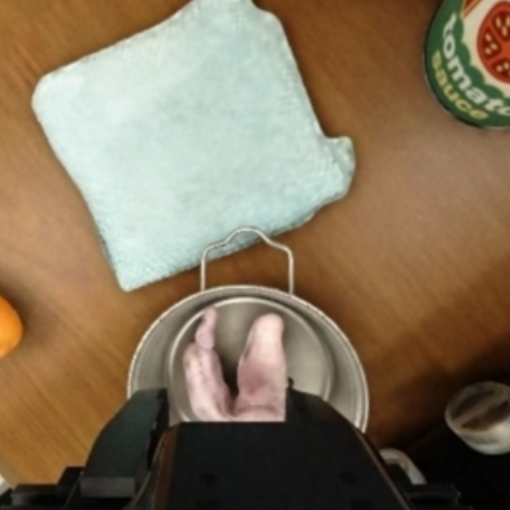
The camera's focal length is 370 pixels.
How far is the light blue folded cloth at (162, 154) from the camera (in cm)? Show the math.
Real size ≈ 11.0 cm
Edges: (84, 198), (302, 79)
Apparent size = √((302 − 84)² + (198 − 79)²) = 248 px
Depth = focal length × real size / apparent size = 370 × 11.0 / 248 = 16.4 cm
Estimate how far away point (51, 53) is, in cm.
17.5
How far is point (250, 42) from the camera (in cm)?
15.4
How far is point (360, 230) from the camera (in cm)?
16.9
